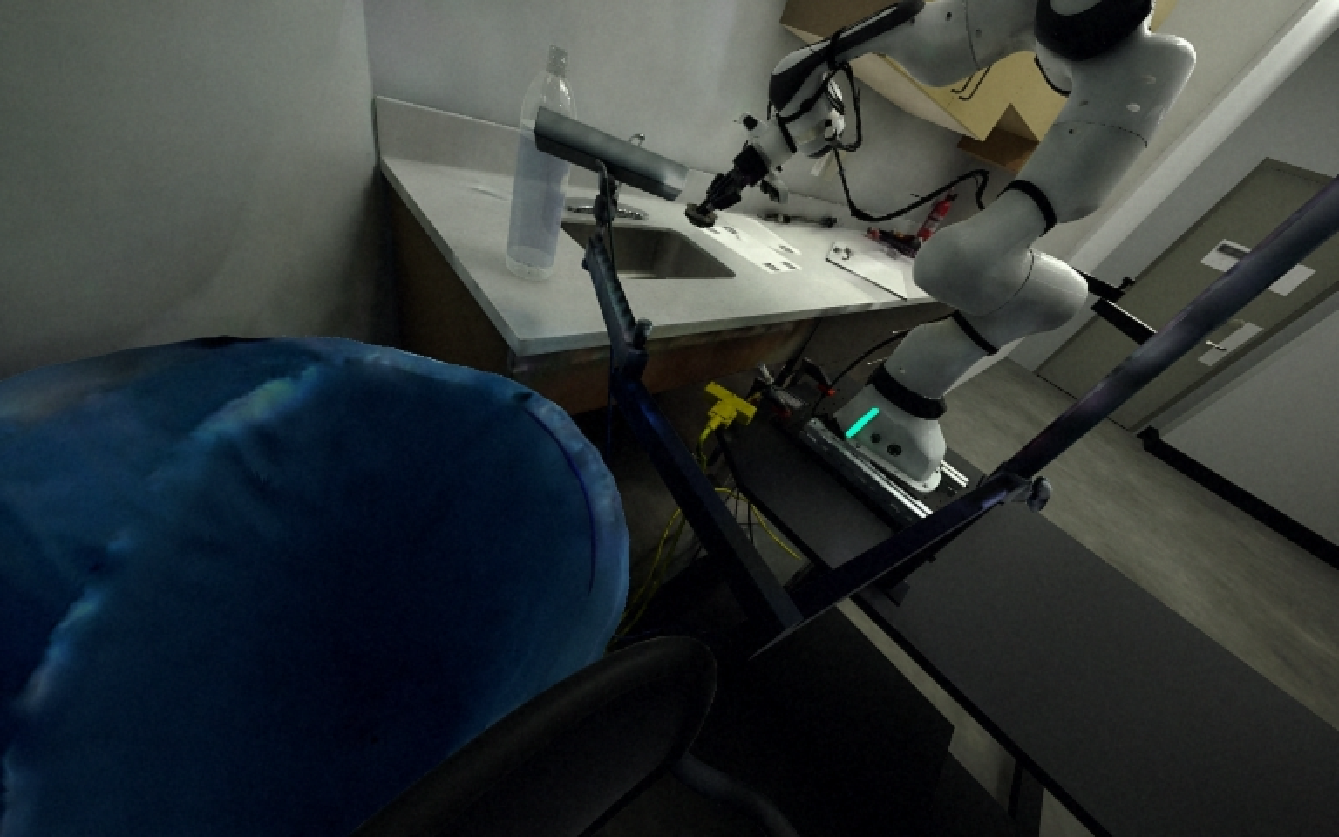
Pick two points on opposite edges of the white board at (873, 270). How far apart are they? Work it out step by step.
Real span ≈ 30.3 cm
Edges: (830, 249), (904, 286)
Span in pixels = √((904 − 830)² + (286 − 249)²) = 83 px
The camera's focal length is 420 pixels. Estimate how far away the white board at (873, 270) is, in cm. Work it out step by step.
Distance = focal length × real span ÷ span in pixels = 420 × 30.3 ÷ 83 = 153.3 cm
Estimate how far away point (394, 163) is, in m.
0.826
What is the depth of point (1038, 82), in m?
1.597
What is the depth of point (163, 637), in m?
0.473
